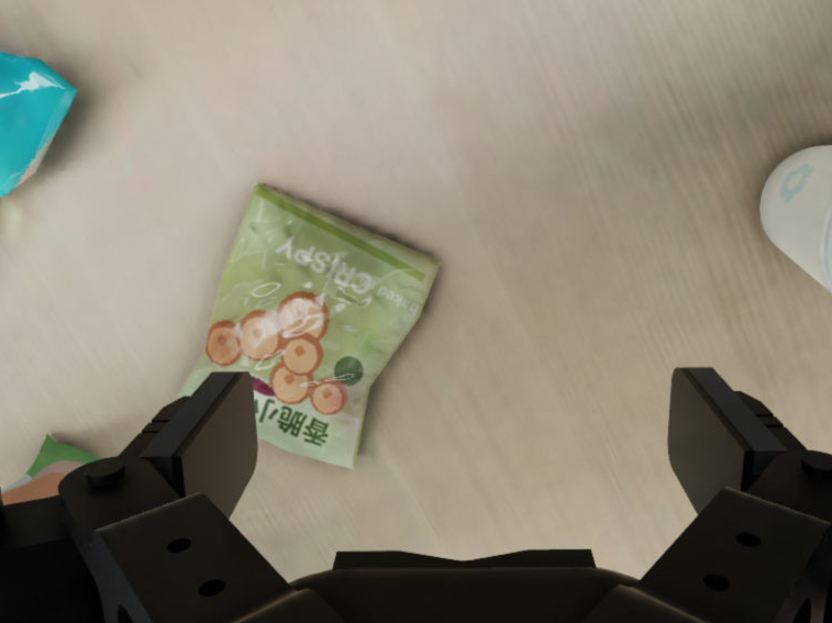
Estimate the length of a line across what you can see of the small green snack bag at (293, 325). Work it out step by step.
Actual size ≈ 8.4 cm
Edge pixels: (217, 293), (385, 365)
Apparent size = sqrt((385 - 217)^2 + (365 - 293)^2) = 183 px
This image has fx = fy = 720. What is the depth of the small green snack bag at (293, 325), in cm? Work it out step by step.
Depth = focal length * actual size / apparent size = 720 * 8.4 / 183 = 33.0 cm
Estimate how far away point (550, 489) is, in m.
0.373
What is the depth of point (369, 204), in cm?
33.9
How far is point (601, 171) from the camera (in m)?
0.334
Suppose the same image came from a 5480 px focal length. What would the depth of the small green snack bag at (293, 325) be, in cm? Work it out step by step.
Depth = focal length * actual size / apparent size = 5480 * 8.4 / 183 = 251.5 cm
